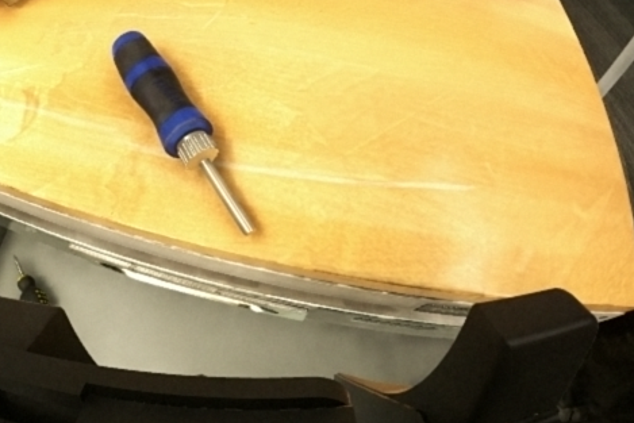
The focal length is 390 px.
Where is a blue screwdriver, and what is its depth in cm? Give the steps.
Position in the image: (195, 133)
Opposite edges: (163, 149), (208, 120)
Span in pixels = √((208 − 163)² + (149 − 120)²) = 54 px
Real span ≈ 3.2 cm
Depth = focal length × real span ÷ span in pixels = 390 × 3.2 ÷ 54 = 23.1 cm
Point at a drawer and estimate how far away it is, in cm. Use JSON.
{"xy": [162, 277], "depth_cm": 27.4}
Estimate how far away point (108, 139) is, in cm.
25.7
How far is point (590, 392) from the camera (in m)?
0.711
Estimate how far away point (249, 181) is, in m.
0.239
